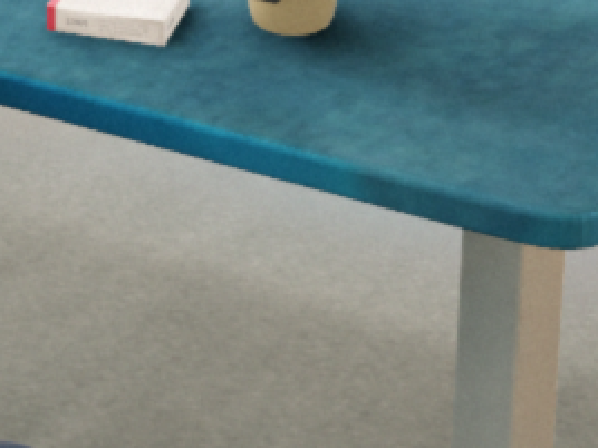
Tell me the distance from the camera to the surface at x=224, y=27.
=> 2.9 m
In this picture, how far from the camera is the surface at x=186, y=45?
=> 2.9 m
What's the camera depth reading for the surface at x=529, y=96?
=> 2.9 m
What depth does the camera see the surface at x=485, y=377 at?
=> 3.2 m
